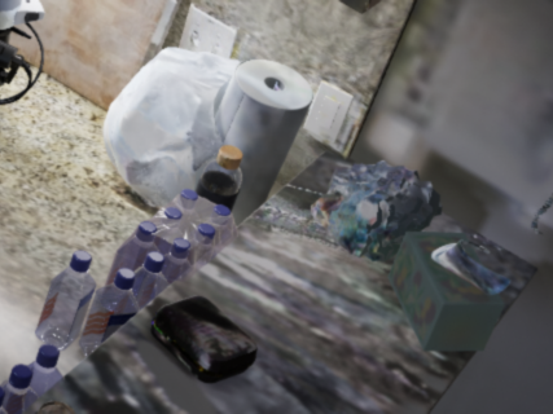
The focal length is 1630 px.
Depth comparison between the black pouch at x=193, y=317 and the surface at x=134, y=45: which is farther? The surface at x=134, y=45 is the more distant one.
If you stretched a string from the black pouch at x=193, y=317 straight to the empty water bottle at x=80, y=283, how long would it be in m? Roughly 0.19 m in a straight line.
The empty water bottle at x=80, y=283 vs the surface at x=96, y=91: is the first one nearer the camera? Yes
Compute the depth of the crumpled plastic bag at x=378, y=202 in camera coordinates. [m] Roughly 2.81 m from the viewpoint.
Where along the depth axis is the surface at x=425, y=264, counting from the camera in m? 2.76 m or so.
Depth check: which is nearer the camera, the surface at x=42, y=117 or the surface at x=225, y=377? Going with the surface at x=225, y=377.
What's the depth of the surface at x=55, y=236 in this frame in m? That's 2.88 m.
